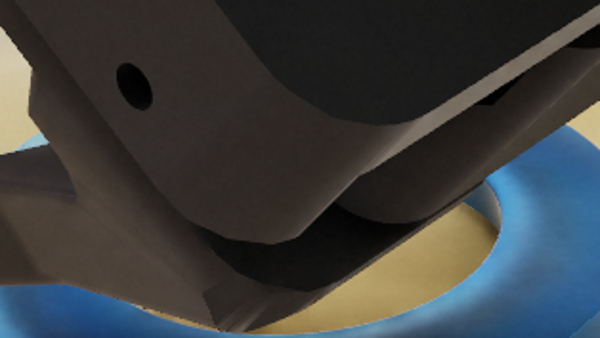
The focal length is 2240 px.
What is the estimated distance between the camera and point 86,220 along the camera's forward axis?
0.487ft

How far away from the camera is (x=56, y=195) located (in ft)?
0.50

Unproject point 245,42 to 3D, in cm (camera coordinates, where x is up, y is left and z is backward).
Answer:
(0.6, 0.2, -10.0)

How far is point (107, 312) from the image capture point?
223 mm

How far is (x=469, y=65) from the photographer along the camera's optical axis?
0.344ft

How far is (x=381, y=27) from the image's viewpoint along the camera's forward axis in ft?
0.34

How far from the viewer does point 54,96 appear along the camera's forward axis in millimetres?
134

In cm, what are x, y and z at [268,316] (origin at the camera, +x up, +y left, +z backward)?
(-0.9, 0.2, -13.3)

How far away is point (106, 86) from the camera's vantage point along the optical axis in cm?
10.9

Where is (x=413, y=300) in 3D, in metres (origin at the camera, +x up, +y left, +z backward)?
(-0.014, -0.012, -0.233)

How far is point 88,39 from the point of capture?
10.8cm

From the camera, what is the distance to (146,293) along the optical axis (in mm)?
146
